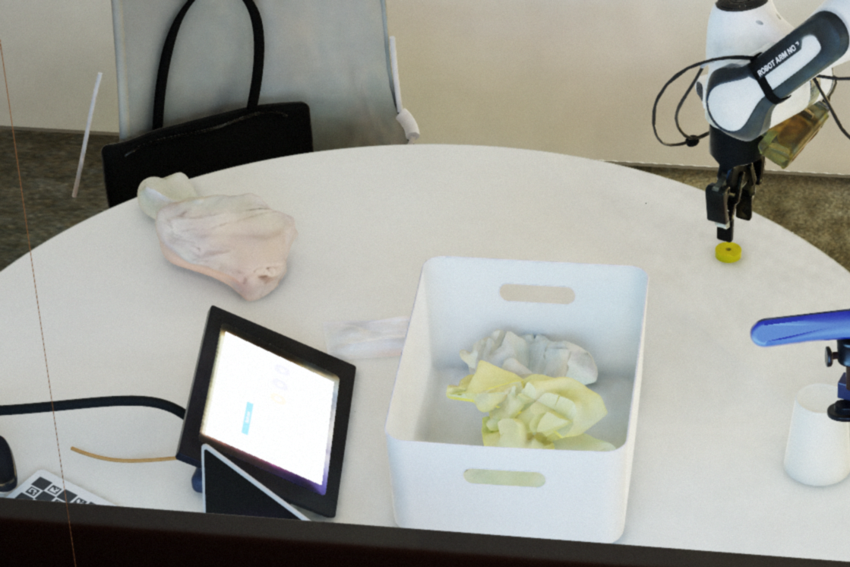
In the real world, how long is the pink cloth @ (218, 248) (meters)? Reply in plain English.
The span of the pink cloth @ (218, 248) along its longest direction is 0.19 m.
Can the hand, opened 0.2 m, get around the pink cloth @ (218, 248)?
Yes.
For this image, determine the depth of the white mug. I need it in meters. Reply in plain English.
Measured from the camera, the white mug is 3.44 m away.
